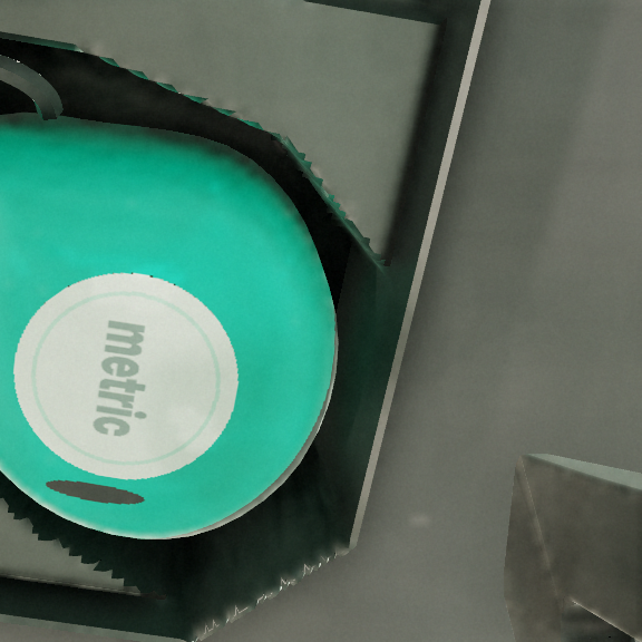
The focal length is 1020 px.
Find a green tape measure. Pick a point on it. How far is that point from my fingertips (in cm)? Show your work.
Where the fingertips would meet: at (146, 519), depth ≈ 9.3 cm
Green tape measure: at (193, 371), depth ≈ 13.6 cm
Forward = object depth - fingertip depth = 13.6 - 9.3 = 4.3 cm
Right of the fingertips ≈ 0.3 cm
Down from the fingertips ≈ -1.1 cm
Total distance = √(forward² + right² + down²) = √(4.3² + 0.3² + (-1.1)²) = 4.4 cm
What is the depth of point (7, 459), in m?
0.14
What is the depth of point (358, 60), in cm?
13.2
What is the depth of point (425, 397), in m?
0.18
